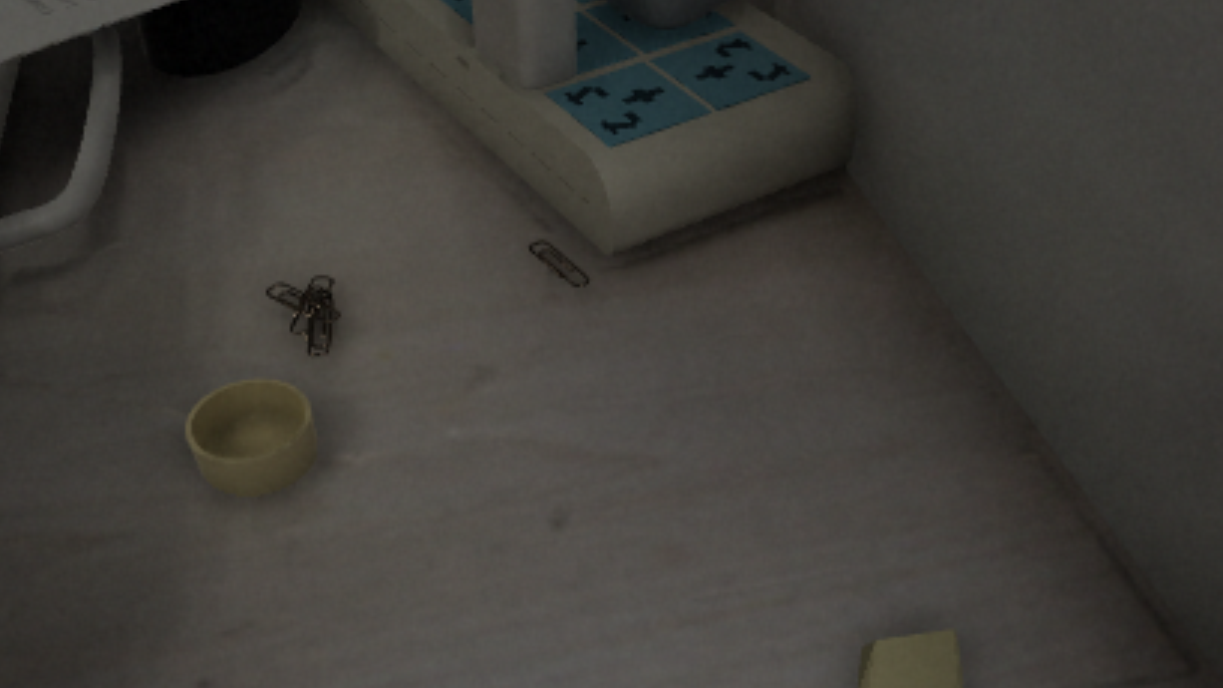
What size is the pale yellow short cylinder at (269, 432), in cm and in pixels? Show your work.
True span ≈ 2.9 cm
Edge pixels: (194, 451), (313, 422)
Span in the image = √((313 - 194)² + (451 - 422)²) = 122 px
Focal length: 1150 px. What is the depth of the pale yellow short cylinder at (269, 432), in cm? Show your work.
Distance = focal length · true span / span in the image = 1150 · 2.9 / 122 = 27.3 cm
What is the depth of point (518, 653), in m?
0.254
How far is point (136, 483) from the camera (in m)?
0.288
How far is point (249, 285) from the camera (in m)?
0.342
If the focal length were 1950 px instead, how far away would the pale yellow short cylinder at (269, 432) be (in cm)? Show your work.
Distance = focal length · true span / span in the image = 1950 · 2.9 / 122 = 46.4 cm
